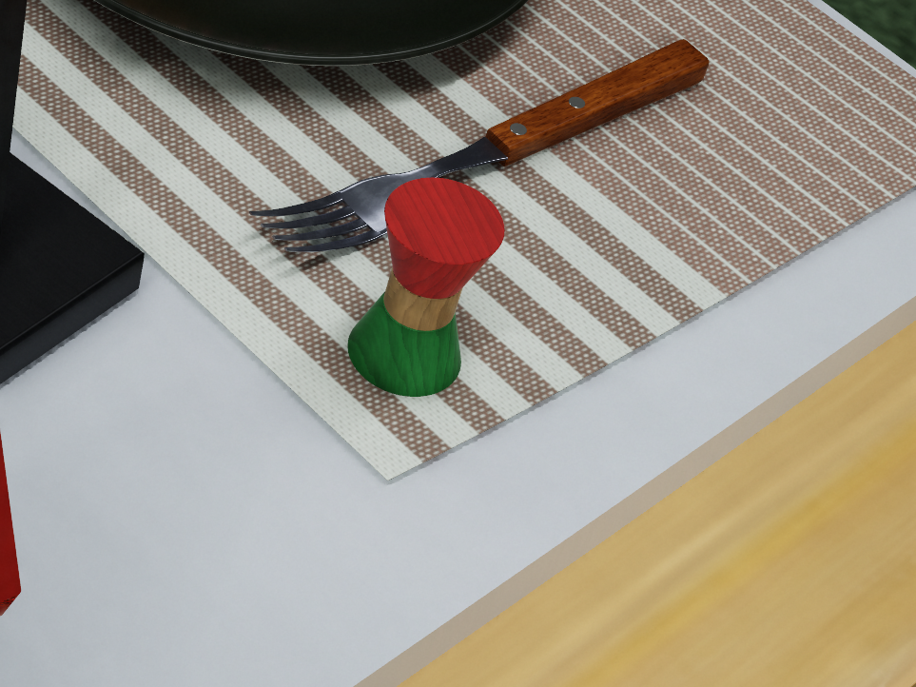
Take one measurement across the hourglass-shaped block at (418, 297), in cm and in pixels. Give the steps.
Actual span ≈ 6.8 cm
Edge pixels: (388, 392), (457, 181)
Span in the image = √((457 - 388)² + (392 - 181)²) = 222 px
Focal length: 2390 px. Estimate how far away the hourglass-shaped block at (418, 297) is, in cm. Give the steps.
Distance from the camera = focal length · actual span / span in the image = 2390 · 6.8 / 222 = 73.2 cm
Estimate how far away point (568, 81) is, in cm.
84.1
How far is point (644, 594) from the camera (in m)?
0.719
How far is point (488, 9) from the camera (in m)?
0.828
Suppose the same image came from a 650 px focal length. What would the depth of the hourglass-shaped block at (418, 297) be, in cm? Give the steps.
Distance from the camera = focal length · actual span / span in the image = 650 · 6.8 / 222 = 19.9 cm
